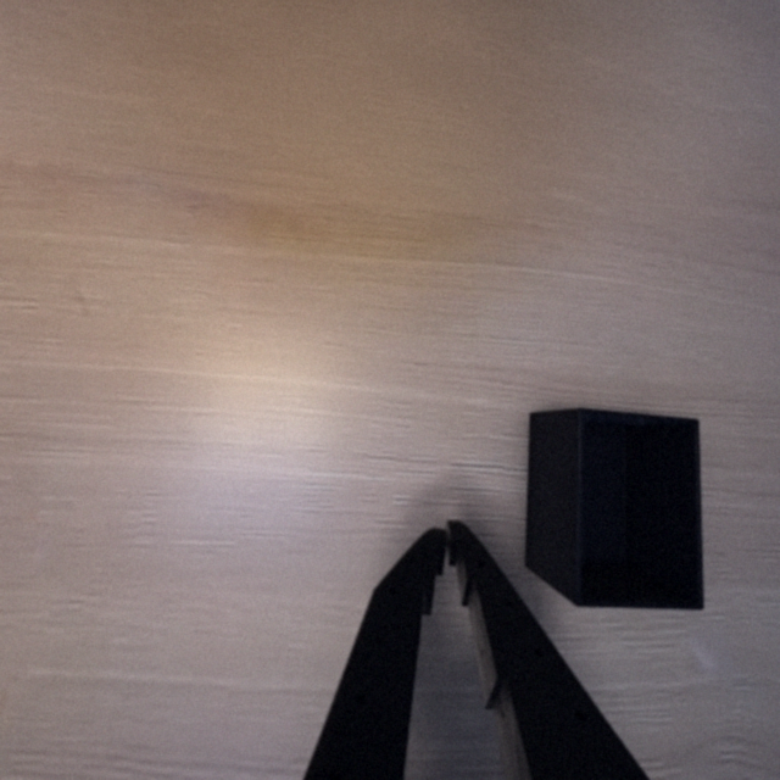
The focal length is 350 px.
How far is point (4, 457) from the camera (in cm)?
13.9
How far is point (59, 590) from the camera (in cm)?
13.7
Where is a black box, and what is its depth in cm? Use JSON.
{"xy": [635, 480], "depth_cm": 16.1}
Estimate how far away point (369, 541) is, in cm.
15.2
